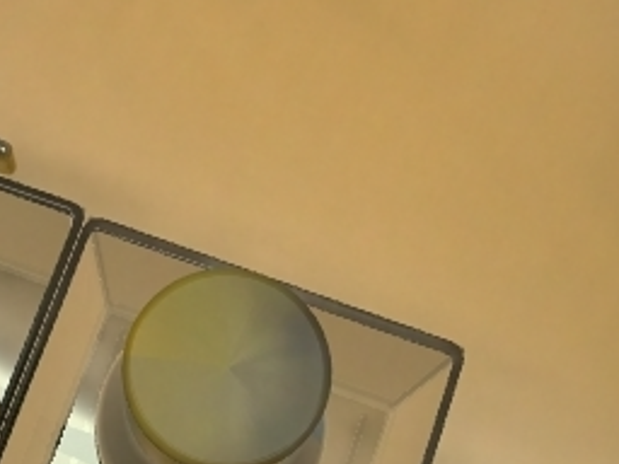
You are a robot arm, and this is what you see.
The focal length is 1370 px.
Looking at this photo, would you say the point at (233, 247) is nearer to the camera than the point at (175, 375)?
no
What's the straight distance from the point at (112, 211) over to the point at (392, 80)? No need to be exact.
about 0.08m
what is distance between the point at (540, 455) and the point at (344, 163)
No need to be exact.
about 0.09m
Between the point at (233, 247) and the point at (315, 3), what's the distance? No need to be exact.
about 0.07m
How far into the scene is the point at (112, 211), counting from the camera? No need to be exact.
about 0.33m
